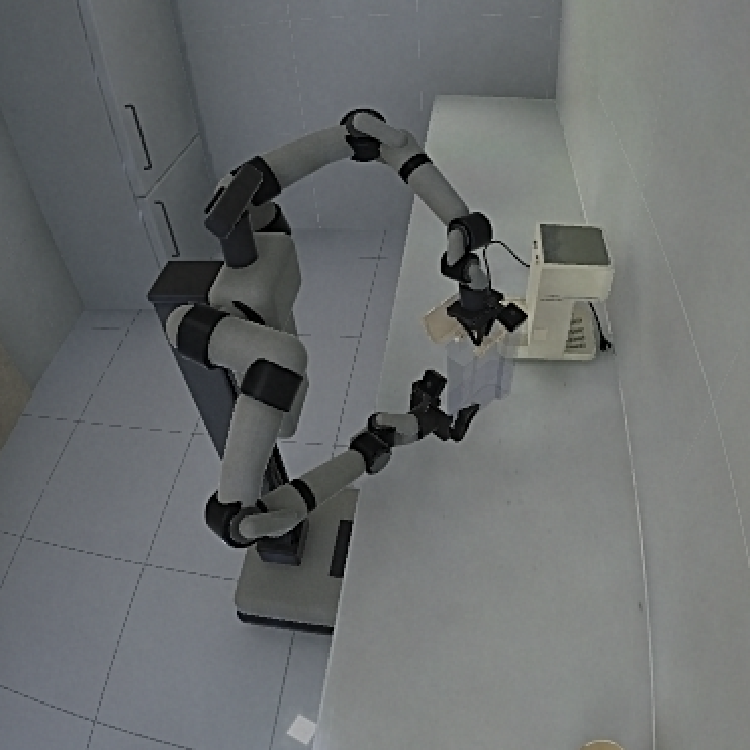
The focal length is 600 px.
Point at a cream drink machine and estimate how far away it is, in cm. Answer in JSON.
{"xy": [577, 253], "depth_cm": 127.3}
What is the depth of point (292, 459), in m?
2.262
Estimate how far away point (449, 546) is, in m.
1.125
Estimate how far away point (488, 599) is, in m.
1.045
